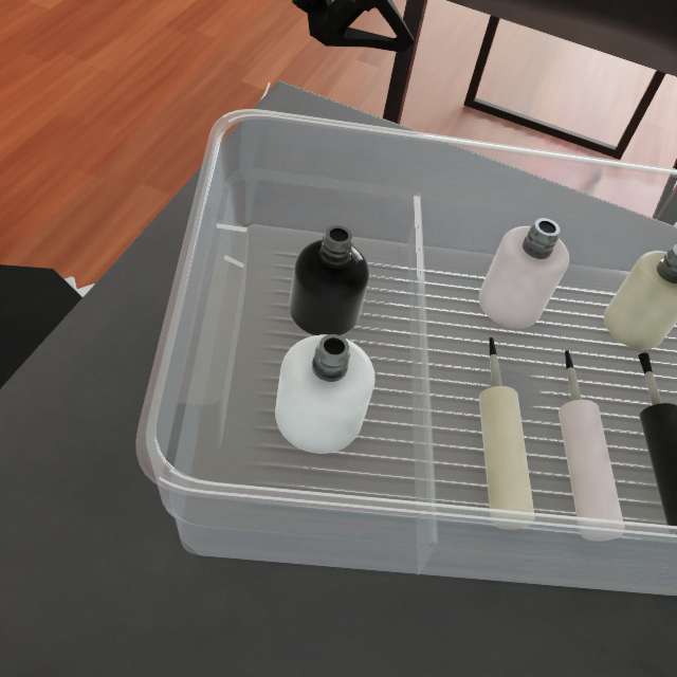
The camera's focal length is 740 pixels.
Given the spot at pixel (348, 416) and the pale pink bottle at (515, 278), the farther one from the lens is the pale pink bottle at (515, 278).
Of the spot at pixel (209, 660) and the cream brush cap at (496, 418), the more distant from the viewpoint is the cream brush cap at (496, 418).
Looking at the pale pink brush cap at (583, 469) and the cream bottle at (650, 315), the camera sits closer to the pale pink brush cap.
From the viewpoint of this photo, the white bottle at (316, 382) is 26.4 centimeters away.
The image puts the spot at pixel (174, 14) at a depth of 183.9 centimeters.
